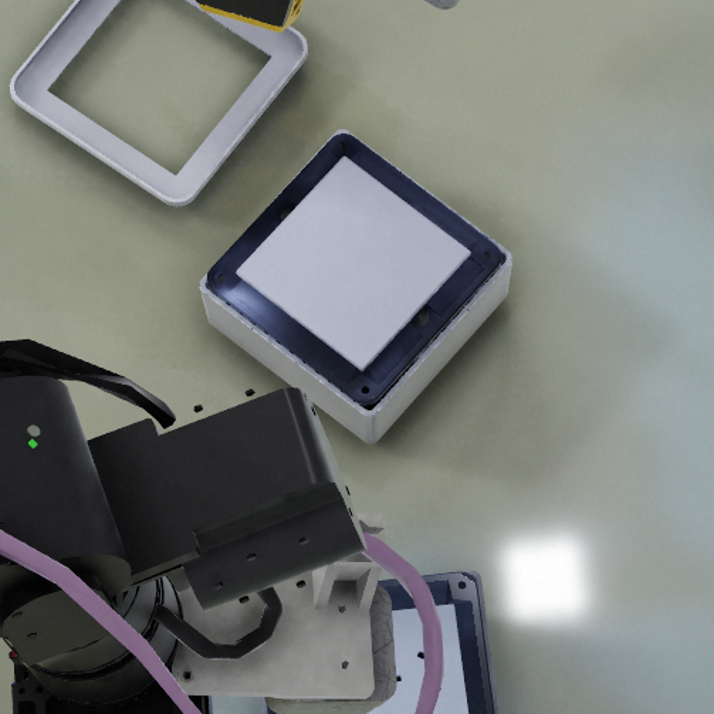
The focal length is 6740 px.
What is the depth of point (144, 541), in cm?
220.9
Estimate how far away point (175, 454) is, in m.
2.218
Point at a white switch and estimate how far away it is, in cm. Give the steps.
Location: (314, 283)
Edges: (262, 213), (451, 357)
Apparent size = √((451 − 262)² + (357 − 213)²) = 238 px
Physical size ≈ 9.0 cm
Distance from the camera = focal length × physical size / apparent size = 6740 × 9.0 / 238 = 254.9 cm
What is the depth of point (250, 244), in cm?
254.9
